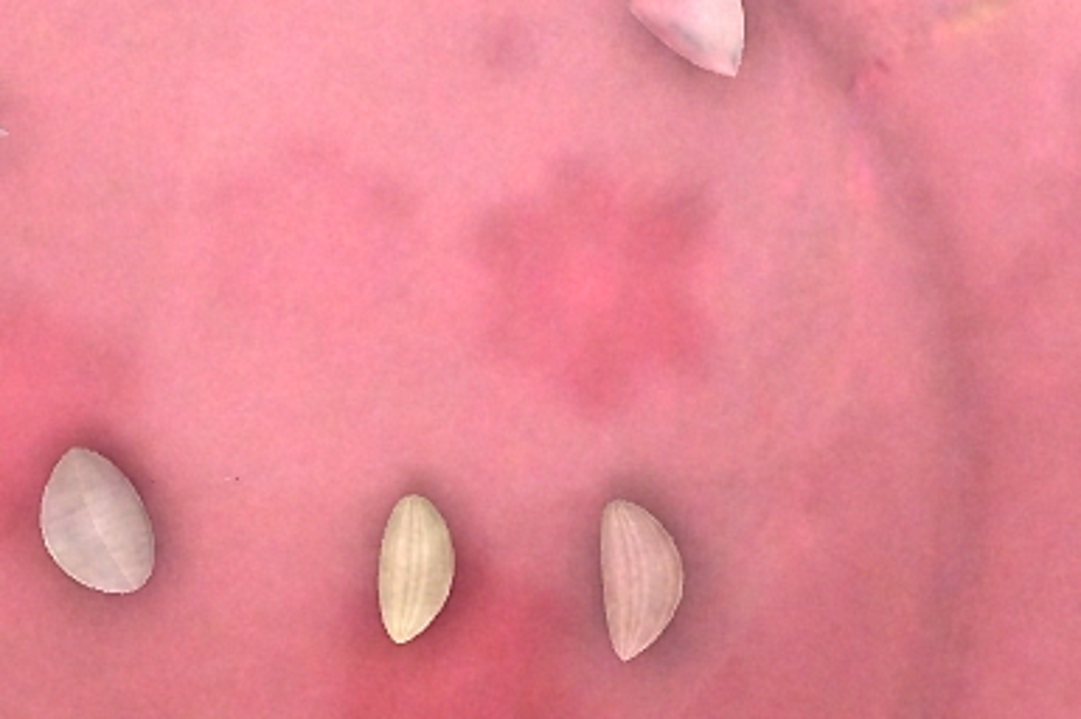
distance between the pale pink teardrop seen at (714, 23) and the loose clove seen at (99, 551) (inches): 4.8
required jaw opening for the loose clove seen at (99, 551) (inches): 0.6
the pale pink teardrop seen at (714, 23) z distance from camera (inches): 11.2
